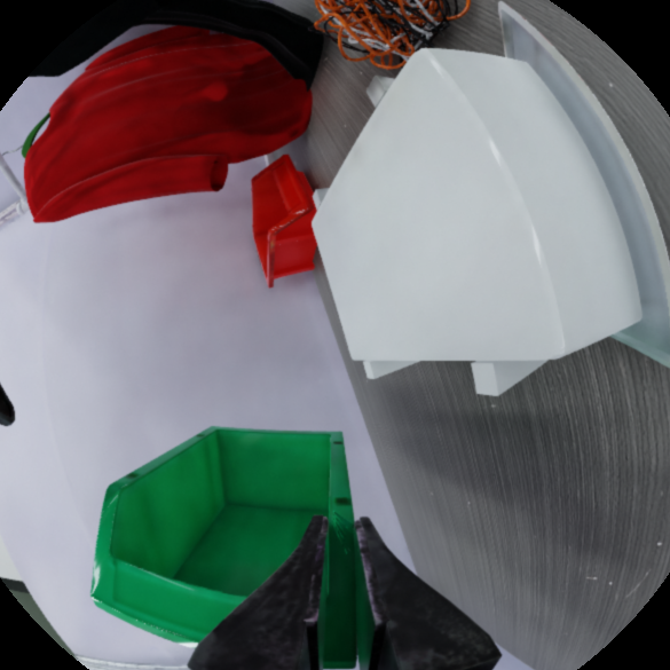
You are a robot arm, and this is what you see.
What's the distance from my viewpoint to the white bin at <518, 188>? Measure in centimetres. Use a full sentence.
As far as I can tell, the white bin at <518, 188> is 5.0 cm from the camera.
how far away is the spot at pixel <135, 101> from the camera in this shot
Measure in centimetres. Use a full sentence.
Seen from the camera, the spot at pixel <135, 101> lies at a depth of 22.2 cm.
What distance is the red bin at <276, 226> from the camera at? Measure in centimetres. Use a full sentence.
The red bin at <276, 226> sits 32.9 cm from the camera.
Depth-wise, how much farther is the spot at pixel <34, 387> than the spot at pixel <110, 146>? Measure in centimetres. Use a full sentence.
Compared with the spot at pixel <110, 146>, the spot at pixel <34, 387> is farther from the lens by 10.0 cm.
ok so the spot at pixel <78, 262> and the spot at pixel <404, 353>, which one is further away from the camera in this shot
Use a full sentence.
Seen from the camera, of the spot at pixel <78, 262> and the spot at pixel <404, 353> the further one is the spot at pixel <78, 262>.
What's the depth of the spot at pixel <99, 291> in this frame? Measure in centimetres. Use a full sentence.
From the viewpoint of this photo, the spot at pixel <99, 291> is 40.2 cm away.
How far is the spot at pixel <274, 426> from where the picture was taken? Measure in centimetres. Use a full sentence.
The spot at pixel <274, 426> lies at roughly 43.1 cm from the camera.
